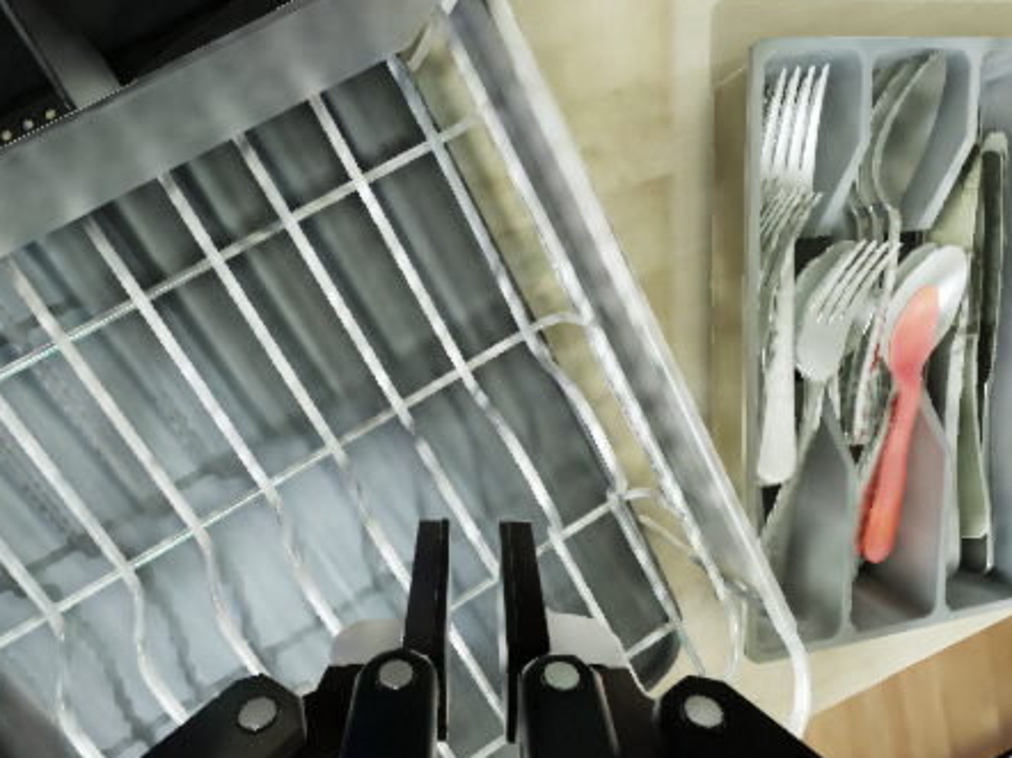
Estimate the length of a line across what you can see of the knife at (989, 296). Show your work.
Actual size ≈ 17.8 cm
Opposite edges: (984, 464), (994, 148)
Apparent size = sqrt((994 - 984)^2 + (464 - 148)^2) = 316 px
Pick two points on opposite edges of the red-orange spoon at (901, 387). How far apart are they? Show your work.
Actual size ≈ 15.5 cm
Opposite edges: (868, 560), (921, 288)
Apparent size = sqrt((921 - 868)^2 + (560 - 288)^2) = 277 px
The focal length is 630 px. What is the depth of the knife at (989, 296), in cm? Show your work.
Distance = focal length * actual size / apparent size = 630 * 17.8 / 316 = 35.5 cm
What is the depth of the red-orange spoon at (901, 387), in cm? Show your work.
Distance = focal length * actual size / apparent size = 630 * 15.5 / 277 = 35.3 cm
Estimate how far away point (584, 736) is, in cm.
8.3
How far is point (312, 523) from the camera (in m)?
0.29
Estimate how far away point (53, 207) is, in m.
0.19
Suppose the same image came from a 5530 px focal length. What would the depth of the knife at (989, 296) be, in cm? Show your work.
Distance = focal length * actual size / apparent size = 5530 * 17.8 / 316 = 311.5 cm
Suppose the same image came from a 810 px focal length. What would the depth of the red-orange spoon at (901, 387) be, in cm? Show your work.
Distance = focal length * actual size / apparent size = 810 * 15.5 / 277 = 45.3 cm
